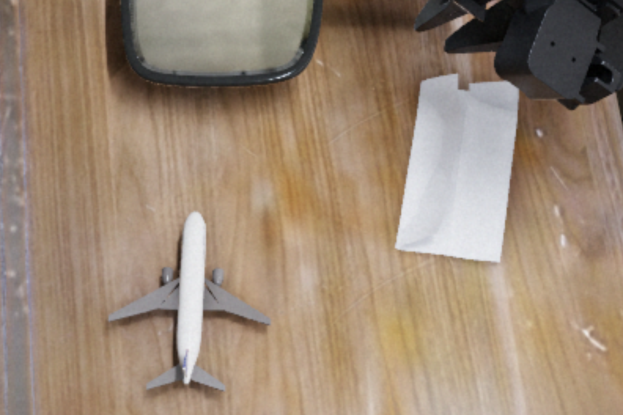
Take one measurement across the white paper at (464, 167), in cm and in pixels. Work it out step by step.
Actual span ≈ 7.7 cm
Edges: (409, 159), (511, 174)
Span in pixels = √((511 - 409)² + (174 - 159)²) = 103 px
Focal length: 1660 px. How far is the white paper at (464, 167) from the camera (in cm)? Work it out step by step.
Depth = focal length · actual span / span in pixels = 1660 · 7.7 / 103 = 124.1 cm
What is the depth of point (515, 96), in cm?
126.2
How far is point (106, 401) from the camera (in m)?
1.182
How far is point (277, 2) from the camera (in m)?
1.256
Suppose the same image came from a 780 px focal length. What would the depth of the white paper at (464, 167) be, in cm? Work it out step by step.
Depth = focal length · actual span / span in pixels = 780 · 7.7 / 103 = 58.3 cm
